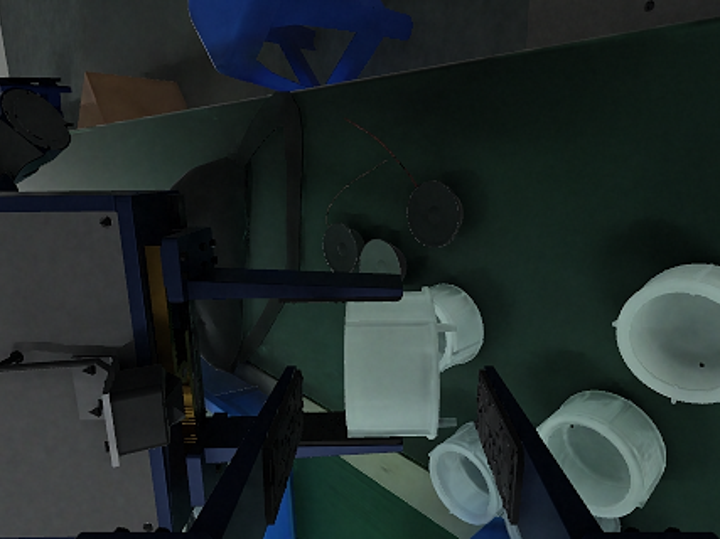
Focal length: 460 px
> Taking 100 cm as the threshold, is the black shoulder bag @ column 218, row 206 beyond it from the camera? Reply YES or NO.
NO
> Taking 90 cm as the threshold, is the dark grey disc @ column 432, row 202 beyond it from the camera? Reply YES or NO.
NO
> Taking 40 cm as the threshold, is the spot at pixel column 584, row 187 beyond it from the camera? Reply YES or NO.
NO
> Taking 10 cm as the threshold, is the spot at pixel column 135, row 477 beyond it from the camera? Reply YES or NO.
YES
